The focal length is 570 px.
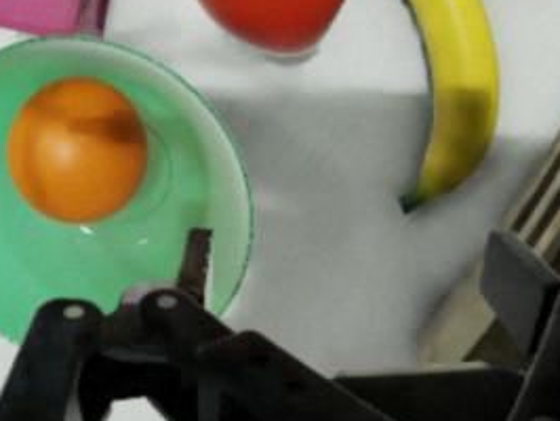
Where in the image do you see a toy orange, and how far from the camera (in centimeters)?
(100,158), 23.5 centimeters

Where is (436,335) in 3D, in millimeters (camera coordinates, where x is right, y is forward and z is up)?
(93, 328, -77)

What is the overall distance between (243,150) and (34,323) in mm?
212

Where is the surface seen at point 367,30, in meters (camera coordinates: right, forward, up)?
(0.047, 0.286, 0.094)

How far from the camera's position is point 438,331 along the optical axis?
1.076ft

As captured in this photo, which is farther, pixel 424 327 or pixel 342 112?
pixel 424 327

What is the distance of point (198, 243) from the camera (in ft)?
0.475

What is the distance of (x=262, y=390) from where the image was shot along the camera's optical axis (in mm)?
85

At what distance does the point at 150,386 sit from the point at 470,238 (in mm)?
256

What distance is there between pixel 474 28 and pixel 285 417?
0.755 ft

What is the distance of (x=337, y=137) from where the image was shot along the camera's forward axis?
0.304 metres

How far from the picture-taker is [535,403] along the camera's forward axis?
8.2 cm

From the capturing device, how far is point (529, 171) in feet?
1.038

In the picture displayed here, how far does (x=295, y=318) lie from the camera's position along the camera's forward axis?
0.339 m

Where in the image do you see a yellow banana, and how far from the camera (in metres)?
(466, 47), 0.257 metres

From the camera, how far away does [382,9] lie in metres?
0.283

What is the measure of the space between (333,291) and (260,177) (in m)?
0.083
